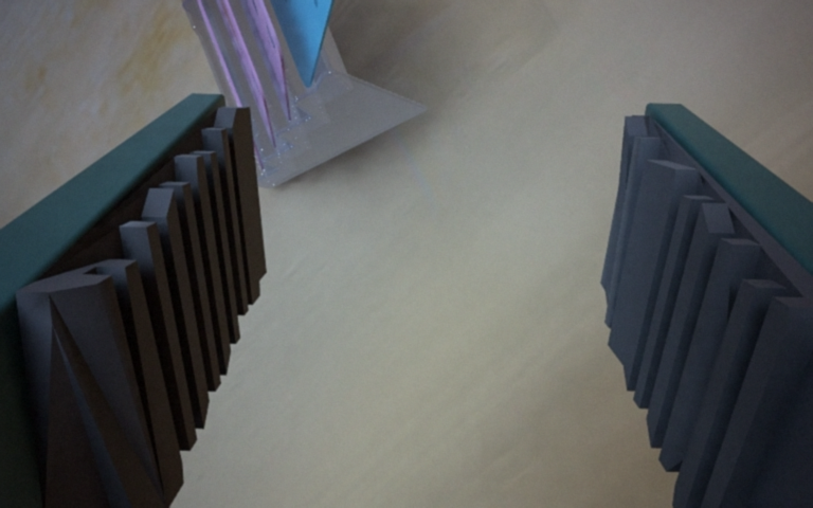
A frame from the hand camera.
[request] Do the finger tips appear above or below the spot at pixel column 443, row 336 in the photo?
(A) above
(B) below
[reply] A
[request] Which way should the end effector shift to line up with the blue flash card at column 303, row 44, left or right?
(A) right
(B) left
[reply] B
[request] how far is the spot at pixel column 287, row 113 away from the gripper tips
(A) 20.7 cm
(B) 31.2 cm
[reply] A
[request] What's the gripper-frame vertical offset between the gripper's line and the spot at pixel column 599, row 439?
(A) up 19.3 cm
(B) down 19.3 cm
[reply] B
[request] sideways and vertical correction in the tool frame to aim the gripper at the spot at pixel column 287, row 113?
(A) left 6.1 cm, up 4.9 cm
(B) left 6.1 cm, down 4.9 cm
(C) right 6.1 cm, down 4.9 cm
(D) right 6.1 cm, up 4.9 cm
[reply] B
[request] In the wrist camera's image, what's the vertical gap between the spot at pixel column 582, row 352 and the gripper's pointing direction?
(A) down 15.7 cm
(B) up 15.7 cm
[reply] A
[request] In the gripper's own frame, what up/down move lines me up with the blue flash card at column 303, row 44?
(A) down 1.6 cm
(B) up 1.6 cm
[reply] A
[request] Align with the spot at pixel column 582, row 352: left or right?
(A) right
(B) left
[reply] A
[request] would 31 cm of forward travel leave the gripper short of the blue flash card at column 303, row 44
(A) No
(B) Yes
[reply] A
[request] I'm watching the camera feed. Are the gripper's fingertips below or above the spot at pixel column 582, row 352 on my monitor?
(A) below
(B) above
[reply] B
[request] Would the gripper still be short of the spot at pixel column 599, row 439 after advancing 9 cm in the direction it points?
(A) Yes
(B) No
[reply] A
